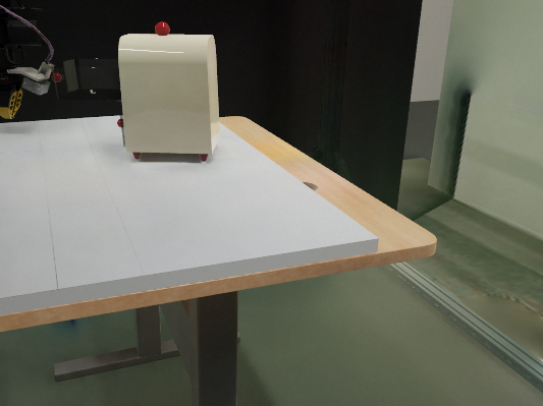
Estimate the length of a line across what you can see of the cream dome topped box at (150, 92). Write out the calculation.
Physical size ≈ 28.3 cm
Edge pixels: (56, 97), (217, 90)
Size in the image = sqrt((217 - 56)^2 + (97 - 90)^2) = 161 px
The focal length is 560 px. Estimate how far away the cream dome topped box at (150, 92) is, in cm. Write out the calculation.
Distance = focal length * physical size / size in the image = 560 * 28.3 / 161 = 98.4 cm
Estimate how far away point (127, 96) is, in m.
0.963
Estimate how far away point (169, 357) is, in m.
1.481
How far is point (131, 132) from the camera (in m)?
0.986
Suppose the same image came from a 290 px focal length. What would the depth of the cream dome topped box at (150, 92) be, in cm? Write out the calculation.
Distance = focal length * physical size / size in the image = 290 * 28.3 / 161 = 51.0 cm
